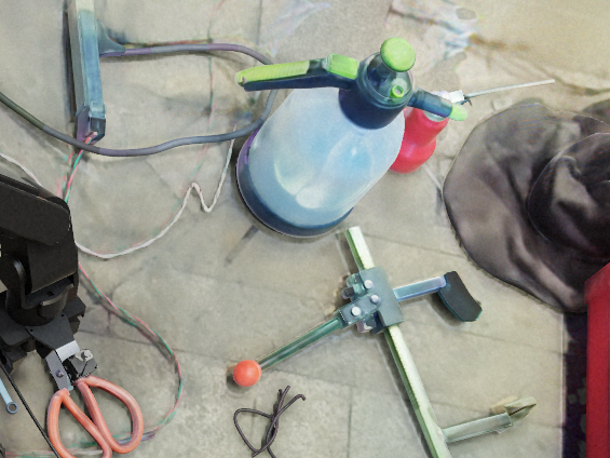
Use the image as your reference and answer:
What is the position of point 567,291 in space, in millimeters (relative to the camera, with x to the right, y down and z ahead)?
(331, 78, 2805)

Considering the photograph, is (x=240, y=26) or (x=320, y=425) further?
(x=240, y=26)

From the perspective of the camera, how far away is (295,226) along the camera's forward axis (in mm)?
2670

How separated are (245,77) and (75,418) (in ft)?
1.42

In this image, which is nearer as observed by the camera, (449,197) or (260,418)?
(260,418)

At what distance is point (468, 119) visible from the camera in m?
2.87

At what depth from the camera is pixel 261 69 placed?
250.0 cm

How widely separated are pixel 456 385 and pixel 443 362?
32mm

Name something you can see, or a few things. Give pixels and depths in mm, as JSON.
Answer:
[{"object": "dark grey cable", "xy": [106, 151], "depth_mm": 2606}, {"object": "blue-grey power strip", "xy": [92, 117], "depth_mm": 2628}, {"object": "pump spray bottle", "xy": [321, 176], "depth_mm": 2566}, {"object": "red handled scissors", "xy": [54, 362], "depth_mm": 2518}]

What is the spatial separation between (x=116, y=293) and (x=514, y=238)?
53.1 centimetres

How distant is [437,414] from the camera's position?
8.817 feet

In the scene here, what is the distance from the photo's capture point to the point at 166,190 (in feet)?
8.77

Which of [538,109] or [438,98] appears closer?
[438,98]

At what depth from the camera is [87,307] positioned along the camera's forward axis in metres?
2.58

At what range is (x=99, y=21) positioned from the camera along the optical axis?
2712 millimetres

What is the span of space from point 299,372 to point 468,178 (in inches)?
14.32

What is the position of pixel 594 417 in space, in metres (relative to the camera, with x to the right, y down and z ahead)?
(0.345, 0.224, 2.648)

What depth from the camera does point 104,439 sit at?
250.2cm
